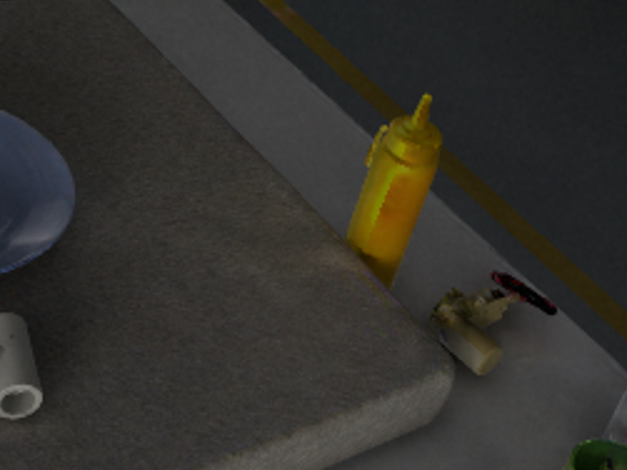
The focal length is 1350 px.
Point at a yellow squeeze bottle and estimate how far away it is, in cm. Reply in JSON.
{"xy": [403, 183], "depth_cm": 95.3}
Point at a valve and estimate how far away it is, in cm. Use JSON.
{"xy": [458, 316], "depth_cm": 99.0}
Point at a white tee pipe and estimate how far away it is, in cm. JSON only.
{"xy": [6, 351], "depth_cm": 79.9}
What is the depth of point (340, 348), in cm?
90.1
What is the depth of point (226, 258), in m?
0.952
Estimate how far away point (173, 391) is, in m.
0.839
